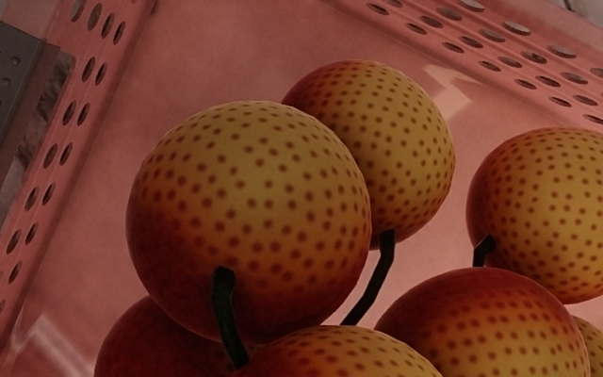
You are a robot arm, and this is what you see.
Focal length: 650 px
(1) The surface at (155, 258) is how far from the camera?
Solution: 82 mm
(2) Using depth, how far is the surface at (509, 118) from the surface at (532, 124)?
Solution: 10 mm
(3) Of the surface at (512, 194) and the surface at (333, 361), which has the smaller depth?
Solution: The surface at (333, 361)
(4) Which has more distance from the camera: the surface at (458, 311) or the surface at (86, 155)?
Solution: The surface at (86, 155)
(5) Camera-to-surface at (532, 124) range?
Solution: 255 mm
(6) What's the distance from my viewpoint to the surface at (509, 118)?
Solution: 254 mm
(7) In three-dimensional space, how far apart are the surface at (512, 194) and the surface at (86, 155)?
Solution: 167 mm
(8) Compute the norm of the vector from the surface at (155, 258) to the surface at (458, 311).
Solution: 45 mm
